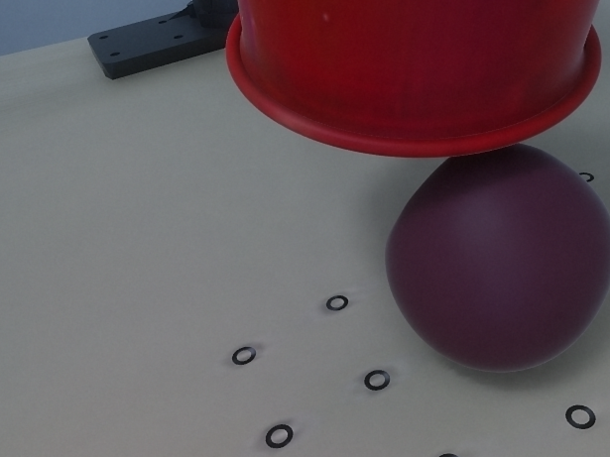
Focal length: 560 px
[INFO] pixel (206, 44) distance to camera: 35 centimeters
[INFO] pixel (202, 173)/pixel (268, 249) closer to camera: pixel (268, 249)
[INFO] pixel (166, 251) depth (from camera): 20 centimeters
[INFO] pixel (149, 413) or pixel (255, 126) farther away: pixel (255, 126)
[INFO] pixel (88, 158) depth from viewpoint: 26 centimeters
